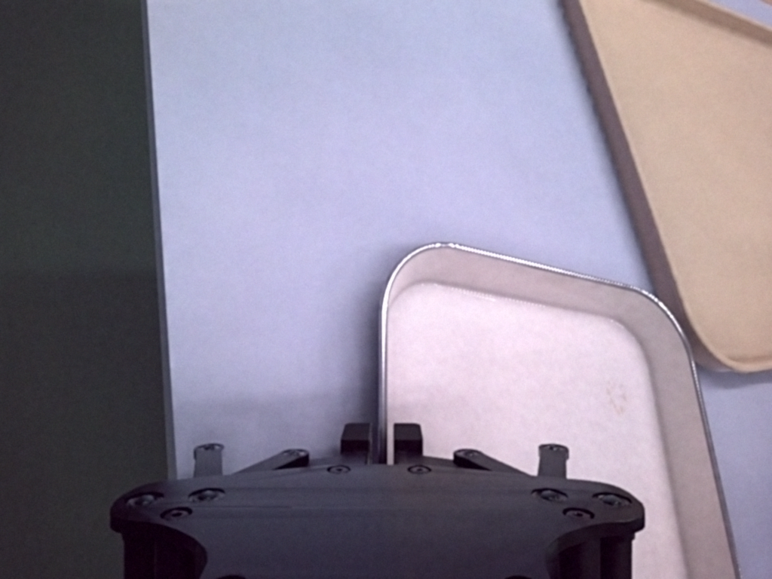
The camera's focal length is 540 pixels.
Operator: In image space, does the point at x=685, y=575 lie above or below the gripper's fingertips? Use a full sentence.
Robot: In the picture, the point at x=685, y=575 is below the gripper's fingertips.
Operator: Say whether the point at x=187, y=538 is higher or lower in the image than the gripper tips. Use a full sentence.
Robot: In the image, the point at x=187, y=538 appears lower than the gripper tips.
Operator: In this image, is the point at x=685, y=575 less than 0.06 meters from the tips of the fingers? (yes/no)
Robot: No
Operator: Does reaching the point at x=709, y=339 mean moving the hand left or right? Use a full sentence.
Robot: For alignment with the point at x=709, y=339, the direction of travel is right.
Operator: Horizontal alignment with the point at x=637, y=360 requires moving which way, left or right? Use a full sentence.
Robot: To grasp the point at x=637, y=360, the jaws have to slide right.
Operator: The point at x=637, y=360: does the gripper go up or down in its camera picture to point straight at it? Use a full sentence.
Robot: To point right at the point at x=637, y=360, the image-frame shift for the gripper is up.
